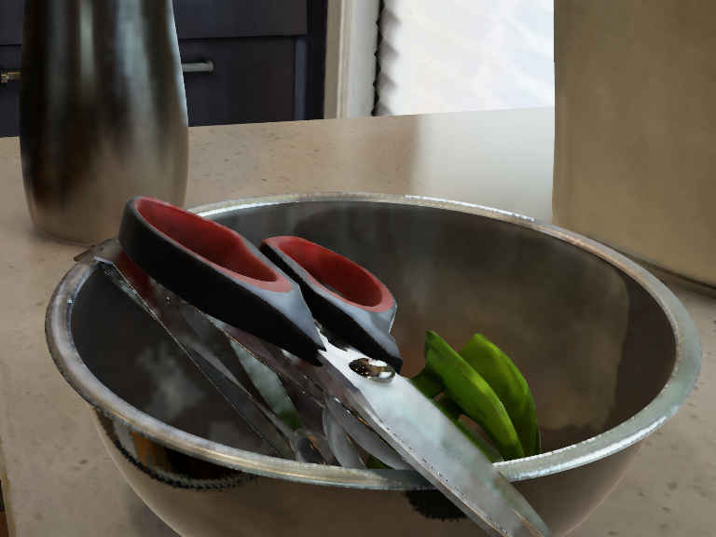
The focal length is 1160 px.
Prompt: Determine the distance from the point at (222, 147) to the point at (598, 311). (Unit: cm) Number only.
Response: 38.7

Prompt: distance from camera to the point at (380, 188) in cm? Number only.
Response: 68.8

Prompt: which is deeper the point at (661, 303) or the point at (475, 323)
Response: point at (475, 323)

Prompt: Find the distance between the point at (91, 242) and the camera. (Unit: cm) Number only.
Response: 58.4

Prompt: Find which of the point at (598, 311) and the point at (559, 102) lies farther from the camera.
Response: point at (559, 102)

Prompt: Next, the distance between the point at (559, 102) and the point at (475, 323). (Unit: cm) Number only.
Response: 20.4

